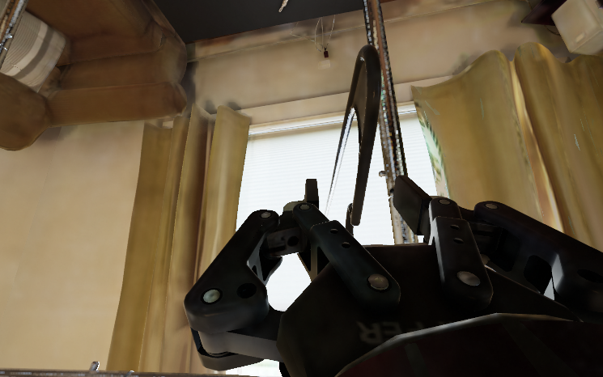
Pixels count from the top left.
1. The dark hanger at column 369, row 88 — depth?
11.9 centimeters
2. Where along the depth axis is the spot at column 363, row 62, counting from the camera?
13.4 centimeters
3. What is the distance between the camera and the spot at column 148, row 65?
131.1 centimeters
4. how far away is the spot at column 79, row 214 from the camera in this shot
155.3 centimeters
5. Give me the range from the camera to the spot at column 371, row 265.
7.9 centimeters
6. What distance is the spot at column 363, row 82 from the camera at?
13.8 centimeters
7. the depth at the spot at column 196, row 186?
119.9 centimeters
